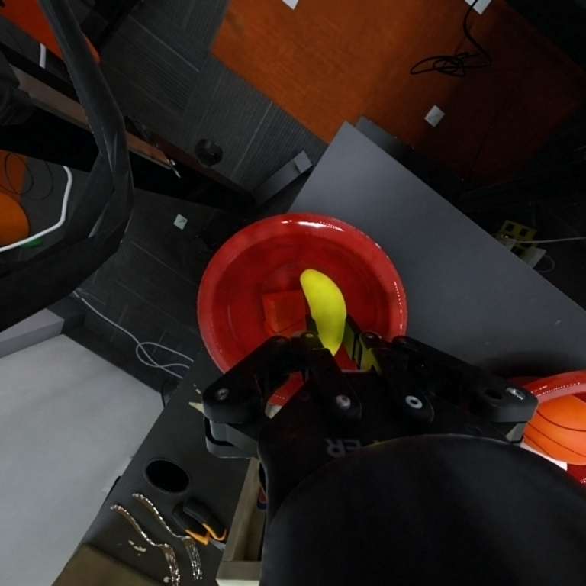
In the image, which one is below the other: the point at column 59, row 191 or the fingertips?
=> The fingertips appear below the point at column 59, row 191 in the image.
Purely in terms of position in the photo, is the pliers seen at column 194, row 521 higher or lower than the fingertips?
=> In the photo, the pliers seen at column 194, row 521 appears lower than the fingertips.
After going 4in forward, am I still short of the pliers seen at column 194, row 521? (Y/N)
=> N
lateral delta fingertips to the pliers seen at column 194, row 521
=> Best guess: 8in to the left.
